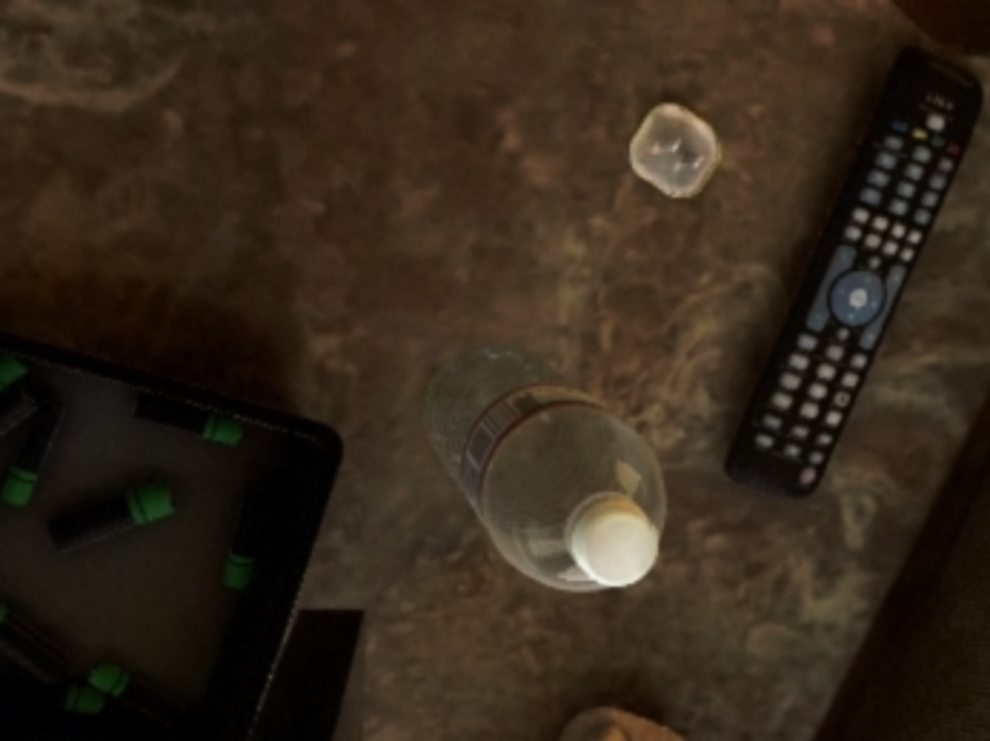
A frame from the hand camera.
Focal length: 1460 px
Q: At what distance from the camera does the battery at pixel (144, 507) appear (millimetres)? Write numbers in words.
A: five hundred ninety-nine millimetres
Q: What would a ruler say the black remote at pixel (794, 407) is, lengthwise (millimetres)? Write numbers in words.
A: two hundred eleven millimetres
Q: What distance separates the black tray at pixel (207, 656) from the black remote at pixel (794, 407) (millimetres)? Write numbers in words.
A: two hundred eighty-three millimetres
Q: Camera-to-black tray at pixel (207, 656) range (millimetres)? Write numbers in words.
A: six hundred thirty-five millimetres
